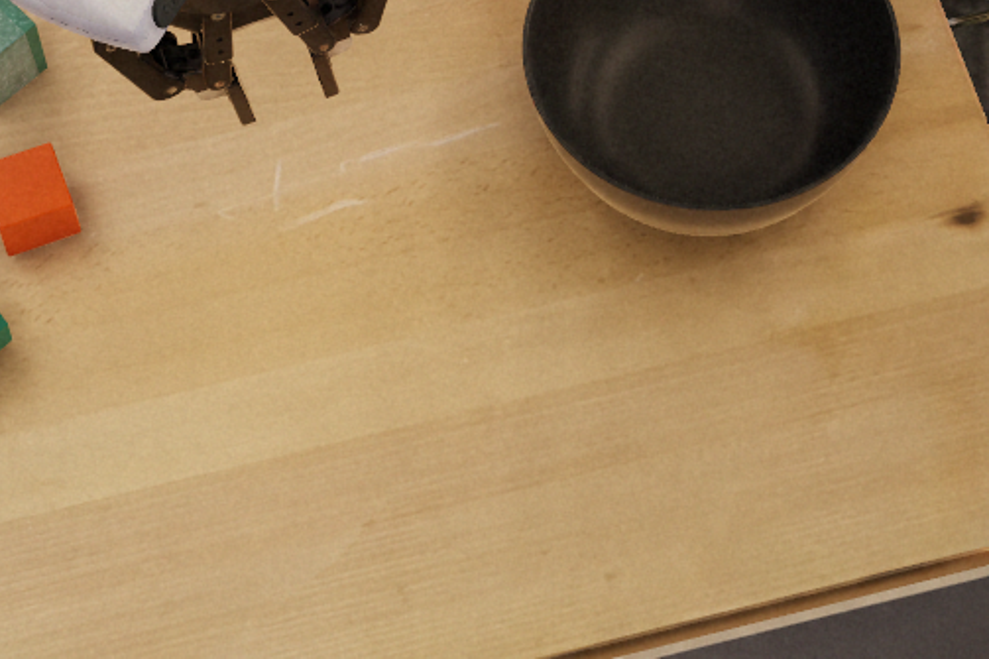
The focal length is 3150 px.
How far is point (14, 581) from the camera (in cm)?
138.1
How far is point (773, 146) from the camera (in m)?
1.463
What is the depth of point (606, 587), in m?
1.366
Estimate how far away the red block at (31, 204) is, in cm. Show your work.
True span ≈ 4.5 cm
Edge pixels: (14, 153), (45, 245)
Apparent span = √((45 − 14)² + (245 − 153)²) = 97 px
Distance from the camera = focal length × true span / apparent span = 3150 × 4.5 / 97 = 146.1 cm
